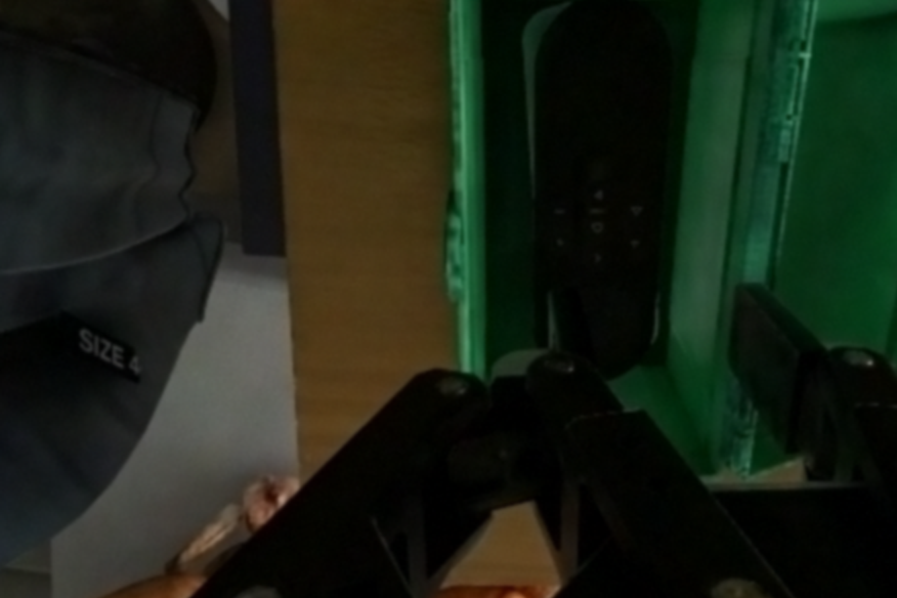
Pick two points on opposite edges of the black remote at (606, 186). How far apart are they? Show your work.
Real span ≈ 3.8 cm
Opposite edges: (532, 185), (665, 188)
Span in pixels = √((665 − 532)² + (188 − 185)²) = 133 px
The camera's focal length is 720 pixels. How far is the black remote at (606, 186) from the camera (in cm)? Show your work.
Distance = focal length × real span / span in pixels = 720 × 3.8 / 133 = 20.6 cm
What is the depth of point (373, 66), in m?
0.223
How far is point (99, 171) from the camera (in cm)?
34.5
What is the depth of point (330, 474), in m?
0.094
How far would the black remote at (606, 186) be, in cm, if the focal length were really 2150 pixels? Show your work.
Distance = focal length × real span / span in pixels = 2150 × 3.8 / 133 = 61.4 cm
